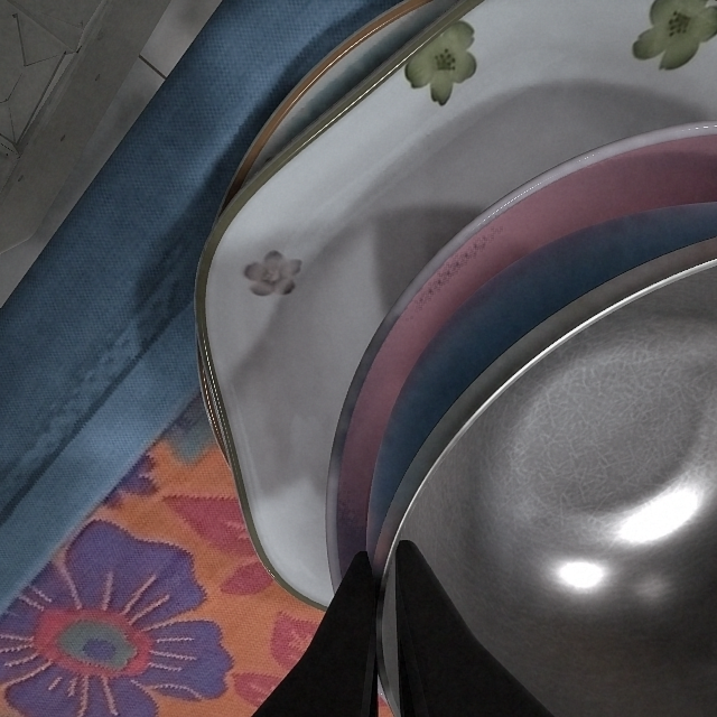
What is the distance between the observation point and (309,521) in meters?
0.189

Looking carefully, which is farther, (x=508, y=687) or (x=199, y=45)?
(x=199, y=45)

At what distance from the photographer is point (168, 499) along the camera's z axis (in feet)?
0.763

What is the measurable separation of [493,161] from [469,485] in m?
0.087

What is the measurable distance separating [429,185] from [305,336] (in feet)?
0.178

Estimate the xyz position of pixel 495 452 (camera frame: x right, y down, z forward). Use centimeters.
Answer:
(3.3, 2.2, 14.9)

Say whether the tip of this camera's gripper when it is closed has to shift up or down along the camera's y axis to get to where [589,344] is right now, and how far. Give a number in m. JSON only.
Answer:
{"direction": "up", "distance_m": 0.041}

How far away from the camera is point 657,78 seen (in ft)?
0.490

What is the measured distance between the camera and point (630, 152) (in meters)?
0.110

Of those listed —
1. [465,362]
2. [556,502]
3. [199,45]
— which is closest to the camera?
[465,362]

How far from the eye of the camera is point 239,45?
0.177 metres

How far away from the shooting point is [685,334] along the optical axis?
0.139m

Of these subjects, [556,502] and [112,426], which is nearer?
[556,502]

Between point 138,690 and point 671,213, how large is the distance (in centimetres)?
28.0

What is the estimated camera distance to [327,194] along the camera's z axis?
150mm

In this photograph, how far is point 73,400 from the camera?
216 millimetres

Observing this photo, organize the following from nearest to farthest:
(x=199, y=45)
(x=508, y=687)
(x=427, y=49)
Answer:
1. (x=508, y=687)
2. (x=427, y=49)
3. (x=199, y=45)

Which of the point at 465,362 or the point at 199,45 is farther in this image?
the point at 199,45

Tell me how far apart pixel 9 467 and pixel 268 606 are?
11.2 cm

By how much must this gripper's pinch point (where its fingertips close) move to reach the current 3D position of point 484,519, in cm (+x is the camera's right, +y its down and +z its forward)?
(2.6, 0.1, 4.1)

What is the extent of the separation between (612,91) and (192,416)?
0.534 ft

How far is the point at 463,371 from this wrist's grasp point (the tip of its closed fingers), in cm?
4.3

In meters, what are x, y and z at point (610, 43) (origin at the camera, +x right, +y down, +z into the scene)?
(0.057, -0.072, 0.142)

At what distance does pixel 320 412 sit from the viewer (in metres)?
0.190

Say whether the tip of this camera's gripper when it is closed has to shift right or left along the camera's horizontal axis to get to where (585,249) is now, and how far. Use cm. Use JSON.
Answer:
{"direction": "right", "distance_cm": 3.0}

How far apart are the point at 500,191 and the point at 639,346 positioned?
0.197ft

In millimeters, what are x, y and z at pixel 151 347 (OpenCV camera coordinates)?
(-69, -4, 210)
